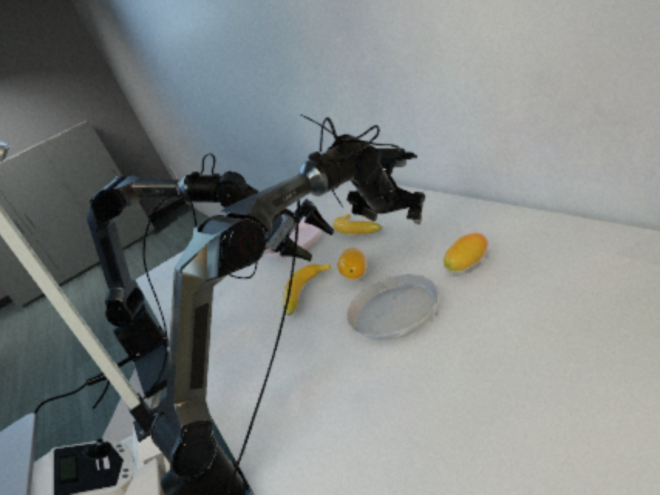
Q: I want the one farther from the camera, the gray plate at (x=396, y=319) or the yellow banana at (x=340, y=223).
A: The yellow banana is further away.
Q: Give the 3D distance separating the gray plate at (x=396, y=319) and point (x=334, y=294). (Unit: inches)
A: 7.9 in
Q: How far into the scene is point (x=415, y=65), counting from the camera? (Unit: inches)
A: It's about 45.2 in away.
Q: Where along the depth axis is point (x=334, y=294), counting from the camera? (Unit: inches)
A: Somewhere near 43.2 in.
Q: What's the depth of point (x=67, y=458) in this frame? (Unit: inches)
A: Roughly 35.8 in.
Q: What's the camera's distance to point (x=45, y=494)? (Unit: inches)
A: The camera is 32.7 in from point (x=45, y=494).
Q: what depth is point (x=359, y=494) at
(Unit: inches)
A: It's 25.6 in away.
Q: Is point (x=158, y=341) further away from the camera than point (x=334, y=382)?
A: yes
